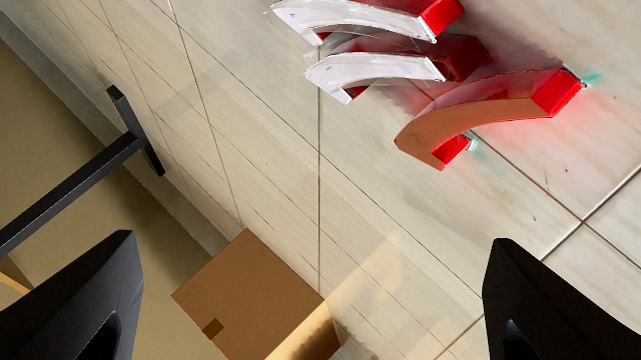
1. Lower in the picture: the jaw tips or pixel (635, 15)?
the jaw tips
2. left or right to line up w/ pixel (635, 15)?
right
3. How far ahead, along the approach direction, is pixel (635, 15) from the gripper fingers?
around 344 mm
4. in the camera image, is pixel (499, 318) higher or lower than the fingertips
lower
